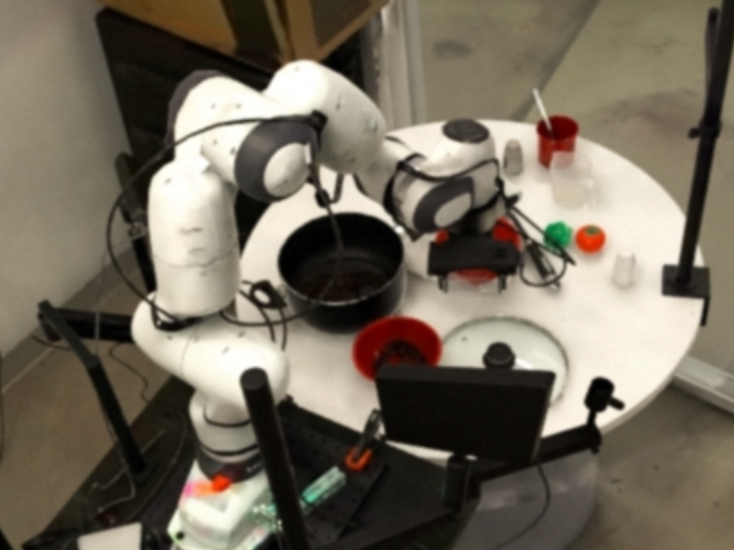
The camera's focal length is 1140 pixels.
> What is the range offset of the clear measuring cup at pixel (x=567, y=176) behind the surface at (x=68, y=547)? Tell me briefly.
0.58 meters, approximately.
> I need the actual distance from the surface at (x=334, y=384) to the red bowl at pixel (x=374, y=332), not the on-screen one. Tell me briefly.
Roughly 0.12 meters in a straight line.
> How much further away from here is the surface at (x=72, y=225) than the red bowl at pixel (x=374, y=332)? Tell me briefly.
The surface at (x=72, y=225) is farther by 0.99 meters.
> Measure how far the clear measuring cup at pixel (x=567, y=176) and the surface at (x=377, y=116) are from each other. Tell me briefly.
About 0.97 meters apart.
> Please compare the surface at (x=587, y=254) and the surface at (x=377, y=116) and say which is nearer to the camera. Tell me briefly.
the surface at (x=377, y=116)
> Straight-line distance, the surface at (x=72, y=225) to the surface at (x=359, y=279)? Tell me briefly.
I get 1.17 meters.
> As seen in the photo, which lies farther from the camera: the surface at (x=359, y=279) or the surface at (x=70, y=145)? Tell me briefly.
My answer is the surface at (x=70, y=145).
> From this vantage point, how far off is the surface at (x=334, y=384)? Tell me briefly.
That's 2.08 meters.
